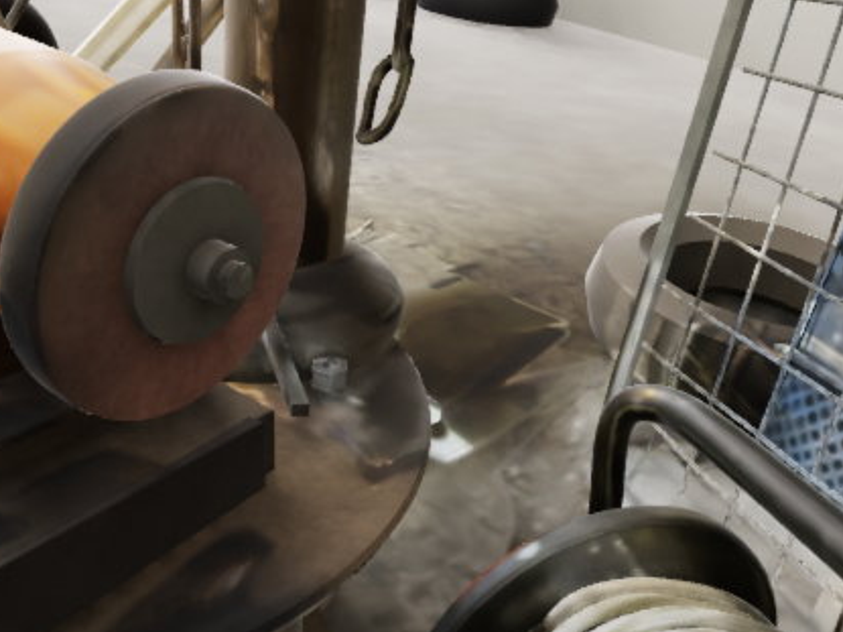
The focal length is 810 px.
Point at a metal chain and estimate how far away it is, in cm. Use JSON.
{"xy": [405, 55], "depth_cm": 42.1}
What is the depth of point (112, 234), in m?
0.243
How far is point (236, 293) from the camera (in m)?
0.273
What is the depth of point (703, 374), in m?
0.873
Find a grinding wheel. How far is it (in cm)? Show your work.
Location: (163, 230)
Endpoints: (70, 403), (230, 83)
Span in the image = √((230 − 70)² + (403 − 83)²) = 358 px
Actual span ≈ 11.3 cm
Distance from the camera = focal length × actual span / span in the image = 810 × 11.3 / 358 = 25.6 cm
